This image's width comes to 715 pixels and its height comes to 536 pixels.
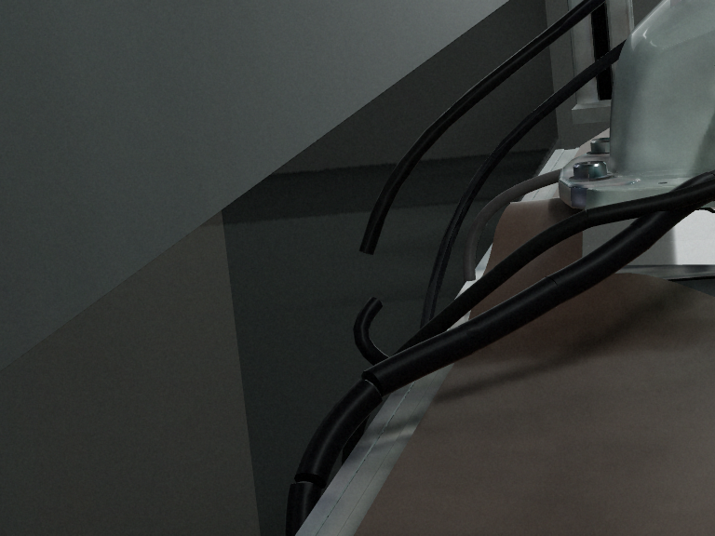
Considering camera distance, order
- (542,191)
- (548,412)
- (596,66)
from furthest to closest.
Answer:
(542,191) → (596,66) → (548,412)

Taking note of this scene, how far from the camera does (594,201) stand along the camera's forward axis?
37.23 inches

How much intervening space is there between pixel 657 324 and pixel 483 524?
0.778 ft

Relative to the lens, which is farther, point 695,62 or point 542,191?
point 542,191

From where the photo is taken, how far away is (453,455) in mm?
736

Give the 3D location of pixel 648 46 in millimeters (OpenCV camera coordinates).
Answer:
(112, -86, 952)

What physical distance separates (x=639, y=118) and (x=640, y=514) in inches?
13.03

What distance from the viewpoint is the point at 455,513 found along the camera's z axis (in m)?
0.670

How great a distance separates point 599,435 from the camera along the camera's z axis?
0.740 meters

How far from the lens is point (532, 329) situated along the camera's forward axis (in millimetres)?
887

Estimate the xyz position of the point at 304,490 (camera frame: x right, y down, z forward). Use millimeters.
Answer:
(-16, 69, 762)

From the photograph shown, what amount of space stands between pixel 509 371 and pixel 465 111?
6.49 inches

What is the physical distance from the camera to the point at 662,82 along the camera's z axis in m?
0.948

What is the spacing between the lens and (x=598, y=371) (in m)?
0.831

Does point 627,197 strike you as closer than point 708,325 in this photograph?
No

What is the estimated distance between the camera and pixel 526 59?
0.981 m

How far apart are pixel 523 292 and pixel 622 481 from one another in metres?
0.138

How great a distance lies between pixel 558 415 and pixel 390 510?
0.357ft

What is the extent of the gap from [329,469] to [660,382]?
115 millimetres

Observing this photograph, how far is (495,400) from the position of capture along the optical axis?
0.804 m

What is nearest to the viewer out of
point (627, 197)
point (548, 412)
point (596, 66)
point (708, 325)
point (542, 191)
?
point (548, 412)

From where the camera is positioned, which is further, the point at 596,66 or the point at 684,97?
the point at 596,66

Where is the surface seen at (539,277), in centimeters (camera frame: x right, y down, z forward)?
(6.8, 0.4, 91.8)
